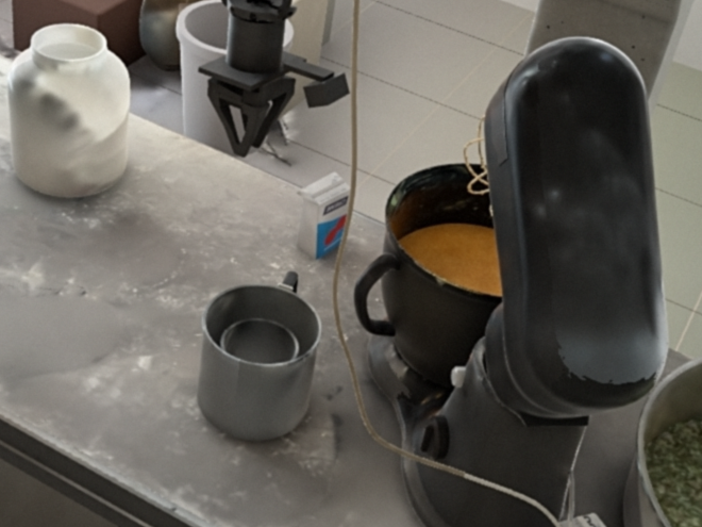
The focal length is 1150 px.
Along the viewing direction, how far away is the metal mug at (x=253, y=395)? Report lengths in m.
1.171 metres.

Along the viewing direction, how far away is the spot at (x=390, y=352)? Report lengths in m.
1.287 metres.

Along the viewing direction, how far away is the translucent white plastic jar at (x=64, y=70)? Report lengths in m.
1.387 metres.

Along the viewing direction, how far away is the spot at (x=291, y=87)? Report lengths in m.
1.199 metres.

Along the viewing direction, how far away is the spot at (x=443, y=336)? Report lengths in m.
1.168 metres.

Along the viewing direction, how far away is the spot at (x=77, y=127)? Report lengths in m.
1.406 metres.

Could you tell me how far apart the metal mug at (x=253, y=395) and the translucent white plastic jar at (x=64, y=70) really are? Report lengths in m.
0.495 metres.

